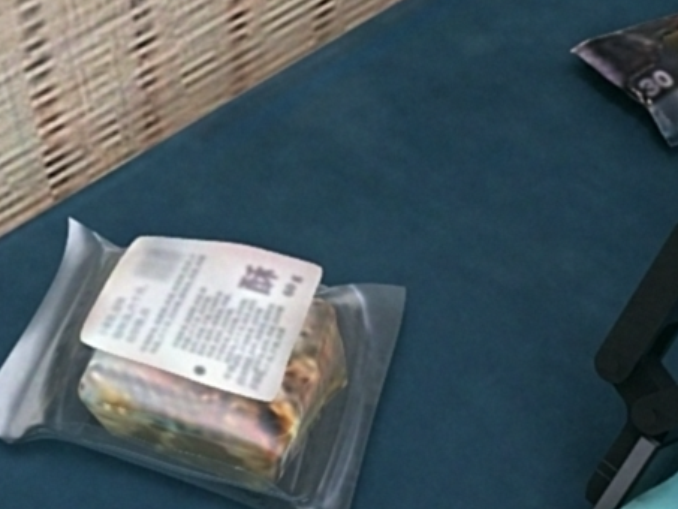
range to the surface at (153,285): 45.2 cm
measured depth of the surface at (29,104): 69.8 cm
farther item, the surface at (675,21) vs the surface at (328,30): The surface at (328,30)
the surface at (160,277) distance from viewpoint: 45.4 cm
